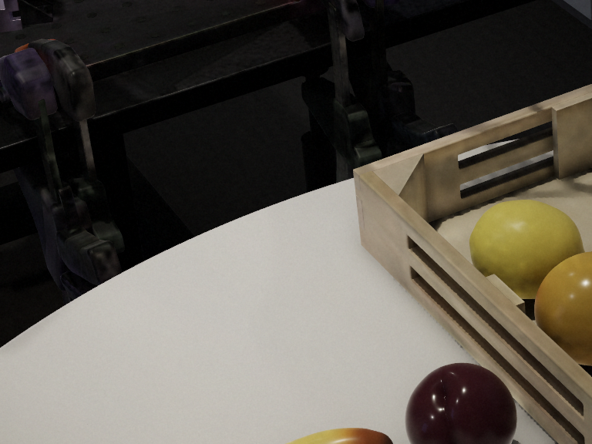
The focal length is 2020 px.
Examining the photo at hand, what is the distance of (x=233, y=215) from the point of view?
256.4 cm

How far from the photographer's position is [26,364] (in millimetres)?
1113

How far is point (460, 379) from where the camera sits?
976 millimetres

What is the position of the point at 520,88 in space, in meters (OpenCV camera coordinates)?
(0.306, -0.182, 2.753)

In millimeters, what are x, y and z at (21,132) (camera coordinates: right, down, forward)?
(-171, -55, 1254)

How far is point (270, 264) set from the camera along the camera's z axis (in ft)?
3.834

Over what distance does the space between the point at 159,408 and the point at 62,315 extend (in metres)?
0.110

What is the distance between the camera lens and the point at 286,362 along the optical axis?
1091 millimetres

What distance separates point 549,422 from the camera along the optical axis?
101.0 cm

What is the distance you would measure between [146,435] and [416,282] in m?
0.176

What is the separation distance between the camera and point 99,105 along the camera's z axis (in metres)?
1.273

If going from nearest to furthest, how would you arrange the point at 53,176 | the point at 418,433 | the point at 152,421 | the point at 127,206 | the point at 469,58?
the point at 418,433 < the point at 152,421 < the point at 53,176 < the point at 127,206 < the point at 469,58

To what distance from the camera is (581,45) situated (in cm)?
283.2

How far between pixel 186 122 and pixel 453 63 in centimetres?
38.6

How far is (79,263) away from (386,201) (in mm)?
212

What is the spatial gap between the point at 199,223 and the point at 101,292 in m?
1.394

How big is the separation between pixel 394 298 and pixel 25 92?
0.851ft

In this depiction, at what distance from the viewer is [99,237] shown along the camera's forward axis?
4.141 feet

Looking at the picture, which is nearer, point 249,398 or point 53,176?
point 249,398

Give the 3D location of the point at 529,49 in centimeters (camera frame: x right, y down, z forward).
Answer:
(32.8, -24.2, 283.8)

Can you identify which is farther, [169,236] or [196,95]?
[169,236]

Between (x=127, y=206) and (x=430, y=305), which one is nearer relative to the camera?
(x=430, y=305)

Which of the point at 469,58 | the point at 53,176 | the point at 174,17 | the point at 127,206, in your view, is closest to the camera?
the point at 53,176
